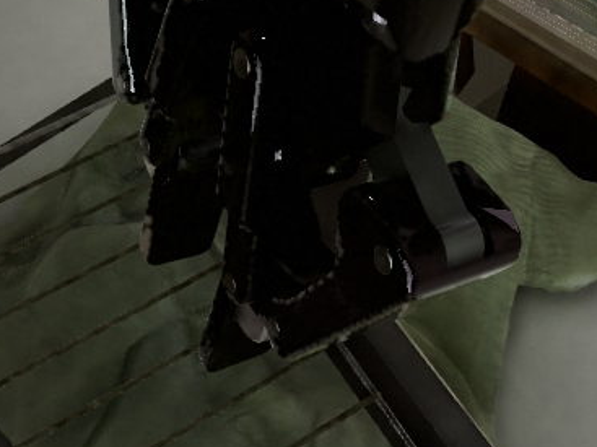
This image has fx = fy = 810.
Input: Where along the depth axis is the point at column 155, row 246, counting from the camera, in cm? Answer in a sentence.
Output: From the lens, the point at column 155, row 246 is about 23.7 centimetres away.
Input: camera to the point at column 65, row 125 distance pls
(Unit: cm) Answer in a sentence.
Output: The point at column 65, row 125 appears at a camera distance of 34.5 centimetres.
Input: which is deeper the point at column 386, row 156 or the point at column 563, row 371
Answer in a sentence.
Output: Between the point at column 386, row 156 and the point at column 563, row 371, the one lying at greater depth is the point at column 563, row 371.
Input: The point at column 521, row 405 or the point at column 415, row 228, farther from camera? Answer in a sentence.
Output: Between the point at column 521, row 405 and the point at column 415, row 228, the greater distance from the camera belongs to the point at column 521, row 405.
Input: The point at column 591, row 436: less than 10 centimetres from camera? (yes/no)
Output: No.
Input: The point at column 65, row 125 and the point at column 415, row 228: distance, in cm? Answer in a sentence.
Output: As the crow flies, the point at column 65, row 125 to the point at column 415, row 228 is 24.3 centimetres.
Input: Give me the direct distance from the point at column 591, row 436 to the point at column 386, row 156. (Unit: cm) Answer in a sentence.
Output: The segment joining the point at column 591, row 436 and the point at column 386, row 156 has a length of 25.0 centimetres.
